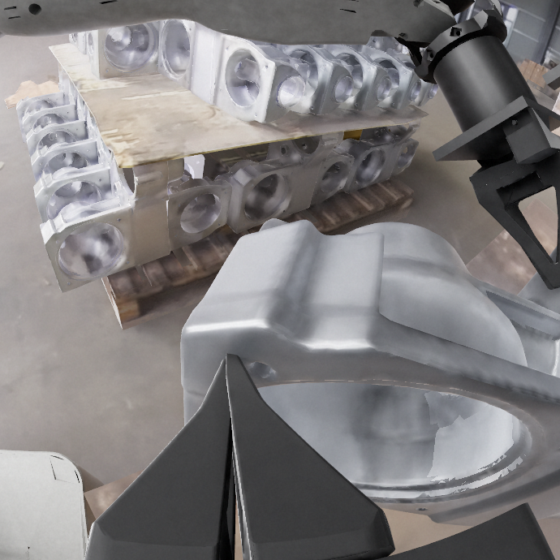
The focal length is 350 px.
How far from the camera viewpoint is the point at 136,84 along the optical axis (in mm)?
741

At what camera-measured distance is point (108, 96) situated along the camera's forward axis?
2.183 ft

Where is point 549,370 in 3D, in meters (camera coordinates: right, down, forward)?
(0.159, 0.056, 0.163)

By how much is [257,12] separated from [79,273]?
700 mm

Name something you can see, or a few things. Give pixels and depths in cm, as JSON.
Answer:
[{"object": "tan wooden board", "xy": [134, 135], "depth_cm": 55.8}]

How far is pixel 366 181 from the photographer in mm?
1256

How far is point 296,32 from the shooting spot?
19.0 cm

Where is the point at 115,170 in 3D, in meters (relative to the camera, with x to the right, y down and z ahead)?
(-0.350, -0.231, 0.673)

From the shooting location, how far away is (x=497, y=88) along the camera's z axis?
15.5cm

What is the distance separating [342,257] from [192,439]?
77 millimetres

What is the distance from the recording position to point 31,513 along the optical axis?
315 mm

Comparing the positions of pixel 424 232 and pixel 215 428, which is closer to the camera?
pixel 215 428

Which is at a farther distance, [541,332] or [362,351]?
[541,332]

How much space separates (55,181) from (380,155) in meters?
1.06

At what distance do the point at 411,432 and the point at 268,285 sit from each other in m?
0.18

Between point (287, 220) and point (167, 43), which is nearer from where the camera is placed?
point (167, 43)

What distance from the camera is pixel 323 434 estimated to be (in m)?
0.23

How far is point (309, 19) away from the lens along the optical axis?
179mm
